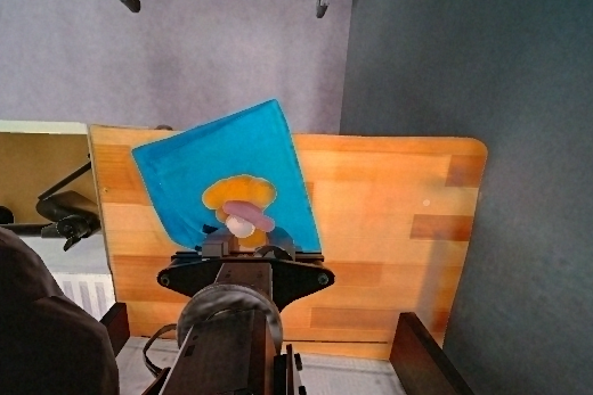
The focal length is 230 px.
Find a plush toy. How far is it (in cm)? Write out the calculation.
Pixel: (237, 198)
Opposite edges: (226, 178), (268, 232)
Size in pixels = √((268 - 226)² + (232 - 178)²) = 68 px
Real size ≈ 5.0 cm
Distance from the camera = focal length · real size / size in pixels = 230 · 5.0 / 68 = 16.9 cm
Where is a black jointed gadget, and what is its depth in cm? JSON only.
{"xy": [73, 220], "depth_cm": 28.6}
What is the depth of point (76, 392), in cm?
1.4
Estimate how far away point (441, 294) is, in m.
0.258
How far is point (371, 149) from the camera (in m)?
0.220
